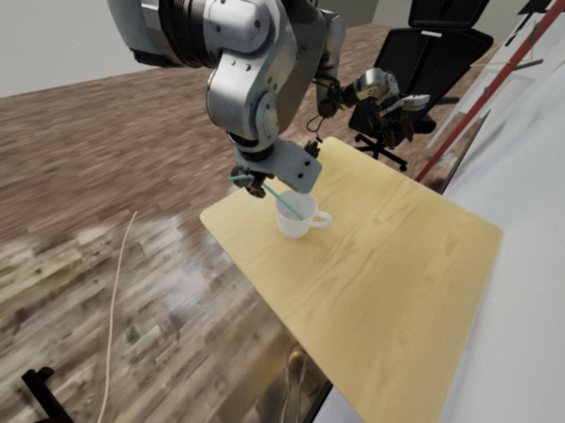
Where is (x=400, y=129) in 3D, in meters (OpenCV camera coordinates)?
(0.910, -0.632, 1.420)

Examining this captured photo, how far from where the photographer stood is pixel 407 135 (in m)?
0.578

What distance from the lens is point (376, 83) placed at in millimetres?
494

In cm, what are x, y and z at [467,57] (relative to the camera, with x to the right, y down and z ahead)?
(101.4, -84.5, 100.9)

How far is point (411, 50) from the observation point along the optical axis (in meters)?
1.142

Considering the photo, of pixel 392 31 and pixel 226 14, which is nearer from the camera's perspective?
pixel 226 14

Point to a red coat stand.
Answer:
[548, 18]

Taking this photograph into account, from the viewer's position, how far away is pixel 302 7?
36.6 cm

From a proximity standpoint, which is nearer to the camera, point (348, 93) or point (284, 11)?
point (284, 11)

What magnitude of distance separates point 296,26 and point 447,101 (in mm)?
1469

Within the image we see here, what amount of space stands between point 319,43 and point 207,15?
393 millimetres

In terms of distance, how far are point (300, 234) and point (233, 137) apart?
0.294 metres

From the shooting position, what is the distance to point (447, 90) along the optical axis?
3.693 ft

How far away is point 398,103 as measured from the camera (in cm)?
50.5

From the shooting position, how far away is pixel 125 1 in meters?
0.169

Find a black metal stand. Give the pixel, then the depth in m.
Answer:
(40, 391), 0.739 m

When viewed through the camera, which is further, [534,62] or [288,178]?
[534,62]

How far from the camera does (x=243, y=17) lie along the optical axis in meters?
0.136

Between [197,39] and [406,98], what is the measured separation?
0.539 m
